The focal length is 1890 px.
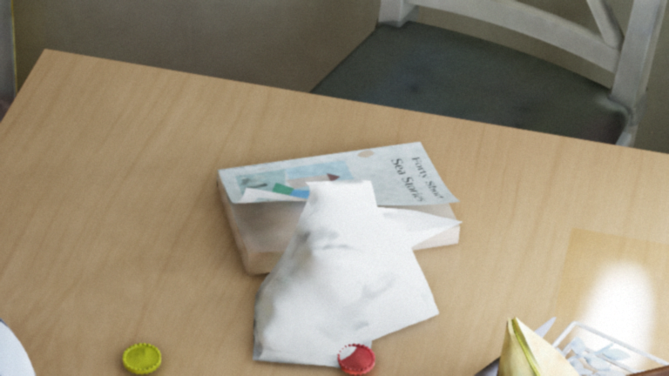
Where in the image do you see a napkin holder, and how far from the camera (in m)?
(602,369), 1.563 m

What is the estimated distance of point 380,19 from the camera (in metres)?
2.453

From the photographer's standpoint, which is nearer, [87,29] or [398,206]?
[398,206]

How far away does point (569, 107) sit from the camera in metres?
2.316

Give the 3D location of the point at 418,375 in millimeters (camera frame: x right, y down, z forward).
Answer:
(71, 159, 1599)

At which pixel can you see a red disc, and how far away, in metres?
[356, 364], 1.600 metres

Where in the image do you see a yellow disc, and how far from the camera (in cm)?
[150,361], 159.3 cm

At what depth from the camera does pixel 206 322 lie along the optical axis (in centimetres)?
163.8

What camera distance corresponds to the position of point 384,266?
165.2 cm

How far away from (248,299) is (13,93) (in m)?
1.203

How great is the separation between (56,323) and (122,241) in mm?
118

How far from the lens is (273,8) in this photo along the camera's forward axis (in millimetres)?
2696

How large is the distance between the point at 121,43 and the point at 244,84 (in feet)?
3.064

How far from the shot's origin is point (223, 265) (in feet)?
5.562

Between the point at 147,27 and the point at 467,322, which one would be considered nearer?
the point at 467,322

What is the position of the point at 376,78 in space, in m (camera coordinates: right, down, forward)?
(0.052, -0.136, 2.344)

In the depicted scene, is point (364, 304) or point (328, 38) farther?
point (328, 38)

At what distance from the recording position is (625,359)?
1.575m

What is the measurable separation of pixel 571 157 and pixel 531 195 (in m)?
0.072

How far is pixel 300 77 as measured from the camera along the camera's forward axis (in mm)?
2764

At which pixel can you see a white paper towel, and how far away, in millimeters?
[384, 287], 1643 millimeters
